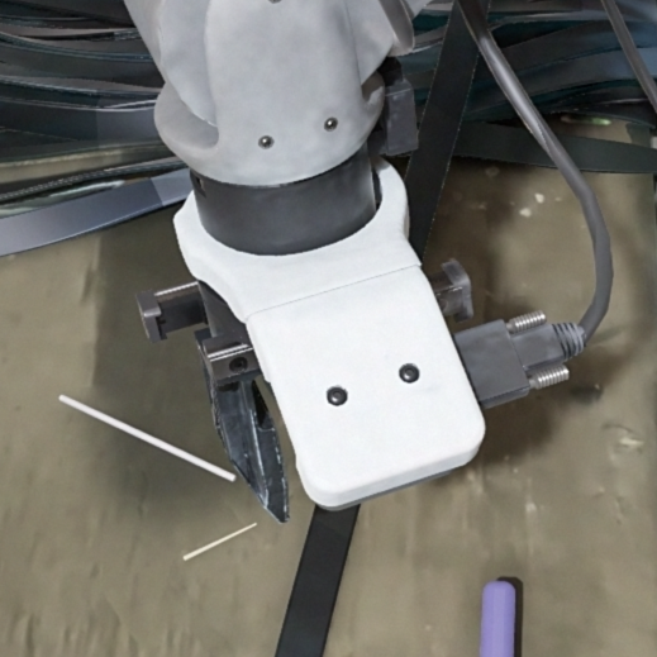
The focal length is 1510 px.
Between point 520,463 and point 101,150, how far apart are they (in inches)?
10.06

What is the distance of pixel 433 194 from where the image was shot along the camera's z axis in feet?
2.08

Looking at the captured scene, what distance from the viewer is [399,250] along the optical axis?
400 millimetres

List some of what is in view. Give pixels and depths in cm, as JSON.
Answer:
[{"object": "black strap", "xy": [322, 556], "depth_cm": 53.8}]

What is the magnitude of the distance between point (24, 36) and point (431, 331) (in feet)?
1.31

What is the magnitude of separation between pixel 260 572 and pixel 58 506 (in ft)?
0.27

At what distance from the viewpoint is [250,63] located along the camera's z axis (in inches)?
14.43

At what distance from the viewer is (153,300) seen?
448mm

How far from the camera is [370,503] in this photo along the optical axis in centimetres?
55.7

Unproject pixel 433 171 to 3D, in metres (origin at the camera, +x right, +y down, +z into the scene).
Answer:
(0.044, -0.066, 0.640)

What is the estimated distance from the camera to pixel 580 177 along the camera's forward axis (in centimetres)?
42.6

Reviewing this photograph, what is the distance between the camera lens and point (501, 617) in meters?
0.49

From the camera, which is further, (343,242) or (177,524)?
(177,524)

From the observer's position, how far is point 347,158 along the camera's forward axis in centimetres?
40.0

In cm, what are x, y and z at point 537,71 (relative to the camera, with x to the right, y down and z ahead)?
(9.4, -11.5, 68.2)

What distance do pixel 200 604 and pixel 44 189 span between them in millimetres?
222

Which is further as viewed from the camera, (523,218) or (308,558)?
(523,218)
